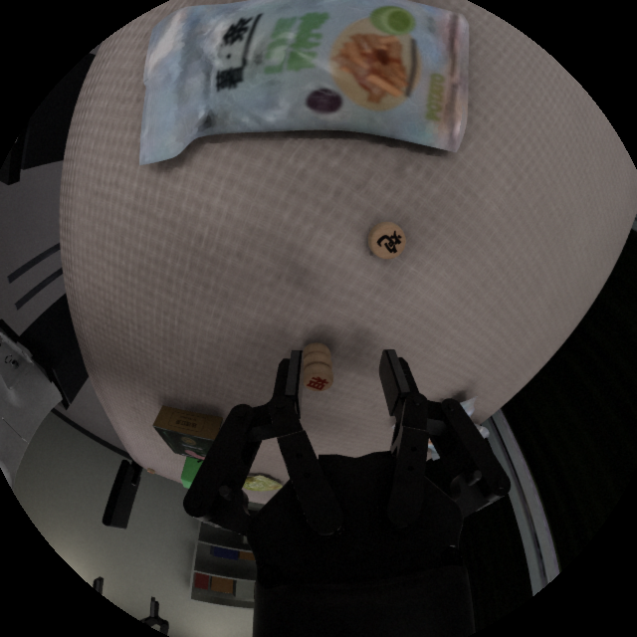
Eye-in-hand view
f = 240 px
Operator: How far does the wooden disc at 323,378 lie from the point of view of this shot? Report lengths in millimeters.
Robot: roughly 180 mm
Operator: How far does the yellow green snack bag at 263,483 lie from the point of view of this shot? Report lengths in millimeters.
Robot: roughly 397 mm
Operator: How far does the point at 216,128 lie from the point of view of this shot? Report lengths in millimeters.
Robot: roughly 98 mm
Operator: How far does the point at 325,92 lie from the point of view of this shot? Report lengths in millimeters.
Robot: roughly 82 mm
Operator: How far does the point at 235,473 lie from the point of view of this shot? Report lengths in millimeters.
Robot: roughly 85 mm
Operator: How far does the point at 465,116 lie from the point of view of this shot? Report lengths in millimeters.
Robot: roughly 90 mm
